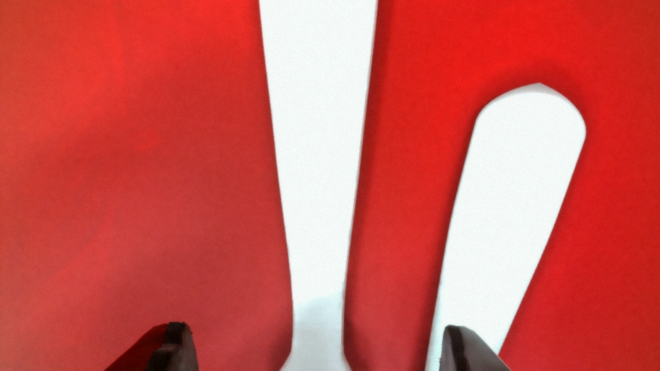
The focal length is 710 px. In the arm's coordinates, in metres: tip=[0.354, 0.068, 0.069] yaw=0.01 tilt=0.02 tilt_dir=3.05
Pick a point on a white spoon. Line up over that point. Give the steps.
White spoon: pixel (493, 210)
Going straight down, the gripper lands at: (323, 172)
Error right in the image ≈ 0.034 m
Error up in the image ≈ -0.005 m
Image right, in the arm's axes = (cos(yaw), sin(yaw)) = (cos(0.01), sin(0.01)) = (1.000, 0.010)
Image up, in the arm's axes = (-sin(yaw), cos(yaw)) = (-0.010, 1.000)
Move = error right × image right + error up × image up = 0.034 × (1.000, 0.010) + (-0.005) × (-0.010, 1.000) = (0.034, -0.005) m
Target = tip + move = (0.354, 0.068) + (0.034, -0.005) = (0.388, 0.063) m
Length of the move = √(0.034² + (-0.005)²) = 0.034 m
Lined up to begin with (within 0.02 m)? 0.034 ≥ 0.02, so no
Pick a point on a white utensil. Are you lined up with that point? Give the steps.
White utensil: pixel (308, 89)
Going straight down, the gripper lands at: (323, 172)
Error right in the image ≈ -0.003 m
Error up in the image ≈ 0.019 m
Image right, in the arm's axes = (cos(yaw), sin(yaw)) = (cos(0.01), sin(0.01)) = (1.000, 0.010)
Image up, in the arm's axes = (-sin(yaw), cos(yaw)) = (-0.010, 1.000)
Move = error right × image right + error up × image up = -0.003 × (1.000, 0.010) + 0.019 × (-0.010, 1.000) = (-0.003, 0.019) m
Target = tip + move = (0.354, 0.068) + (-0.003, 0.019) = (0.351, 0.087) m
Length of the move = √((-0.003)² + 0.019²) = 0.019 m
Lined up (within 0.02 m)? 0.019 < 0.02, so yes
